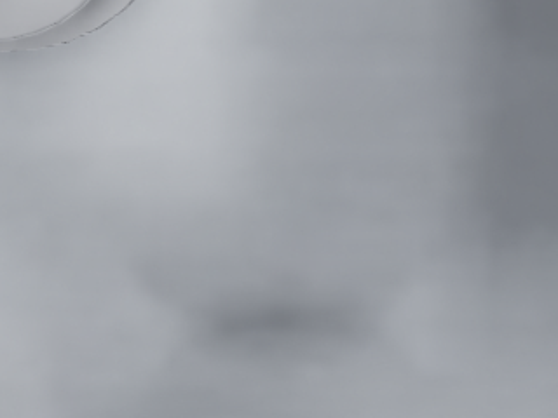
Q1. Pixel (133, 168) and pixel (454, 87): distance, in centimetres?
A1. 3

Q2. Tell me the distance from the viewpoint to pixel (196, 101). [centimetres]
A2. 10

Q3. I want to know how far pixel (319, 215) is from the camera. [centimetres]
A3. 11

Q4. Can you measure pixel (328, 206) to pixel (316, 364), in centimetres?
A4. 2

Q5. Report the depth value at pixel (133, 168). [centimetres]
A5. 11

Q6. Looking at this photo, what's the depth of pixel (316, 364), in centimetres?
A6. 12

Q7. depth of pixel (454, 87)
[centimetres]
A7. 10

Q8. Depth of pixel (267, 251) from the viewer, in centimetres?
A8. 11

